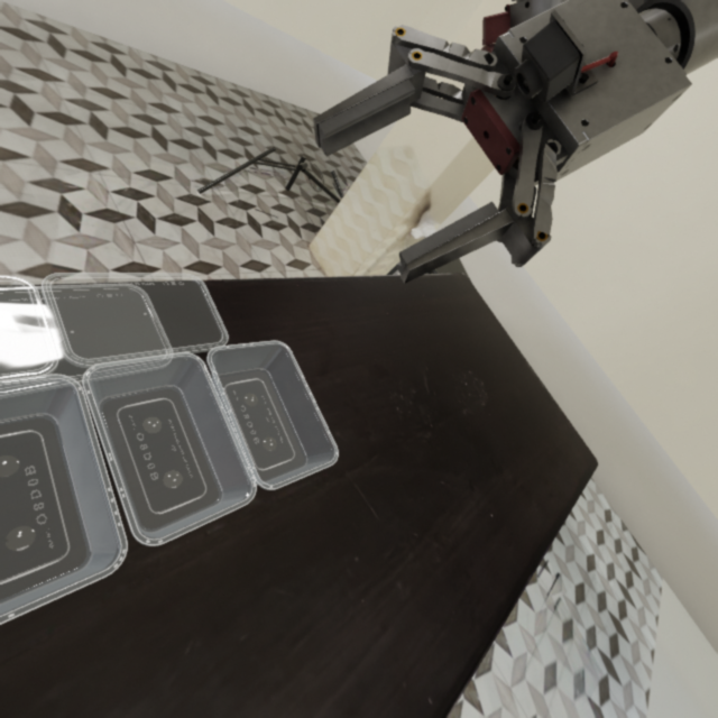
is the camera less than 11 centimetres away from pixel 524,112
No
Which one is deeper in the image, pixel 251,508 or pixel 230,635?
Pixel 251,508
What depth does the camera see pixel 457,110 at? Measure in centimetres.
Approximately 25.7 centimetres
Pixel 456,429 or pixel 328,709, farther from camera?
Pixel 456,429
Find the distance between pixel 230,635 and pixel 457,110. Measure in centimetres.
Approximately 45.2 centimetres
I'd like the distance from the camera to pixel 190,565. Measure in centimetres.
Approximately 36.4 centimetres
